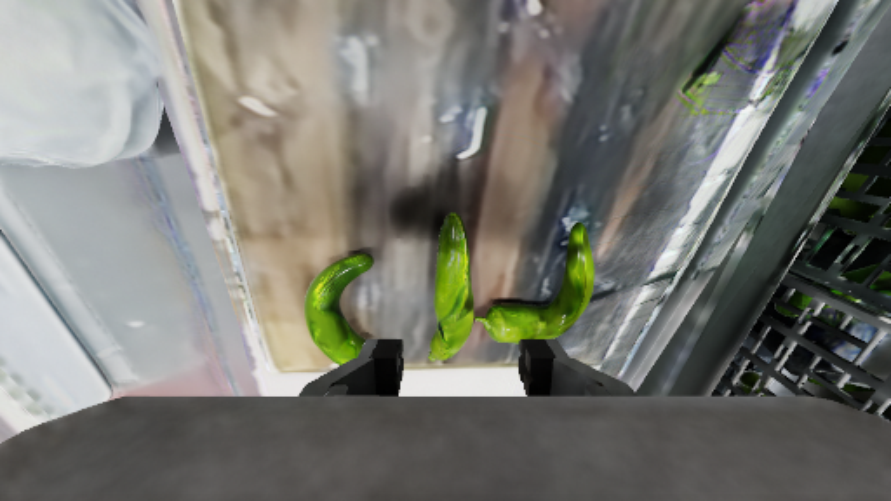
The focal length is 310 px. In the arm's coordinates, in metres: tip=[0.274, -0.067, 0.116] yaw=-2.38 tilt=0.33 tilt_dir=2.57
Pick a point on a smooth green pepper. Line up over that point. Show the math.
Smooth green pepper: at (331, 284)
Where the gripper would land: (439, 210)
Error right in the image ~ -0.092 m
Error up in the image ~ -0.048 m
Image right, in the arm's axes = (cos(yaw), sin(yaw)) = (cos(-2.38), sin(-2.38)) = (-0.724, -0.690)
Image up, in the arm's axes = (-sin(yaw), cos(yaw)) = (0.690, -0.724)
Move = error right * image right + error up * image up = -0.092 * (-0.724, -0.690) + (-0.048) * (0.690, -0.724) = (0.033, 0.098) m
Target = tip + move = (0.274, -0.067) + (0.033, 0.098) = (0.307, 0.031) m
Length of the move = sqrt(0.033**2 + 0.098**2) = 0.103 m
Lined up before moving (within 0.02 m)? 0.103 >= 0.02, so no
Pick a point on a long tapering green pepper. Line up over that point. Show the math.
Long tapering green pepper: at (448, 291)
Where the gripper would land: (439, 210)
Error right in the image ~ 0.005 m
Error up in the image ~ -0.059 m
Image right, in the arm's axes = (cos(yaw), sin(yaw)) = (cos(-2.38), sin(-2.38)) = (-0.724, -0.690)
Image up, in the arm's axes = (-sin(yaw), cos(yaw)) = (0.690, -0.724)
Move = error right * image right + error up * image up = 0.005 * (-0.724, -0.690) + (-0.059) * (0.690, -0.724) = (-0.044, 0.039) m
Target = tip + move = (0.274, -0.067) + (-0.044, 0.039) = (0.230, -0.028) m
Length of the move = sqrt((-0.044)**2 + 0.039**2) = 0.059 m
Lined up before moving (within 0.02 m)? 0.059 >= 0.02, so no
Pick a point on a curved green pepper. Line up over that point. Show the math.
Curved green pepper: at (580, 263)
Where the gripper would land: (439, 210)
Error right in the image ~ 0.128 m
Error up in the image ~ -0.049 m
Image right, in the arm's axes = (cos(yaw), sin(yaw)) = (cos(-2.38), sin(-2.38)) = (-0.724, -0.690)
Image up, in the arm's axes = (-sin(yaw), cos(yaw)) = (0.690, -0.724)
Move = error right * image right + error up * image up = 0.128 * (-0.724, -0.690) + (-0.049) * (0.690, -0.724) = (-0.126, -0.053) m
Target = tip + move = (0.274, -0.067) + (-0.126, -0.053) = (0.148, -0.120) m
Length of the move = sqrt((-0.126)**2 + (-0.053)**2) = 0.137 m
Lined up before moving (within 0.02 m)? 0.137 >= 0.02, so no
